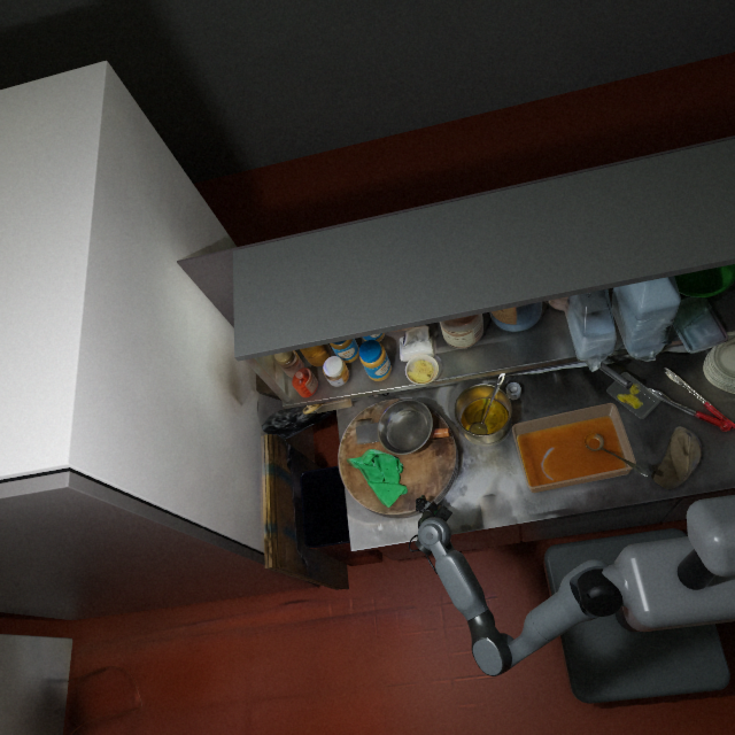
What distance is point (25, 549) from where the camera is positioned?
6.162ft

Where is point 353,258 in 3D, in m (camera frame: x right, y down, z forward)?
(-0.043, -0.326, 2.020)

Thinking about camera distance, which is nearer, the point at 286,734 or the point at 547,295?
the point at 547,295

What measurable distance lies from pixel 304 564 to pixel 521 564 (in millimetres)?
1000

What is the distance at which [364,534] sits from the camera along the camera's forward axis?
2.393 metres

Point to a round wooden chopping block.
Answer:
[441,461]

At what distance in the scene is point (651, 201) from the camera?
1876 mm

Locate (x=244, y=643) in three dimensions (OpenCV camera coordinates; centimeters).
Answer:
(-57.3, 128.1, 312.2)

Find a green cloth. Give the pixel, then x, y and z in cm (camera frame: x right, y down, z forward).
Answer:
[389, 488], at (7.8, 42.2, 234.4)

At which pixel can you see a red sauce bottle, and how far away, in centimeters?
(301,380), 226.0 centimeters

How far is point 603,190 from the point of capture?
1.925 metres

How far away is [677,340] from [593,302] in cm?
34.3

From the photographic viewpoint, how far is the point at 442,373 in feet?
7.477

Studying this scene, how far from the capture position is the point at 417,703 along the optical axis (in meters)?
2.861

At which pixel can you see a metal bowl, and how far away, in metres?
(405, 417), 2.417 metres

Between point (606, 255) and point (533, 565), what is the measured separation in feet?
5.402

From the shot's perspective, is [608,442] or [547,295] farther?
[608,442]

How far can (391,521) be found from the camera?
2391 mm

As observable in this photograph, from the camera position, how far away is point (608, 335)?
2060 millimetres

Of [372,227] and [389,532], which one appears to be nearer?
[372,227]

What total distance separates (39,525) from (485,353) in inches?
56.11
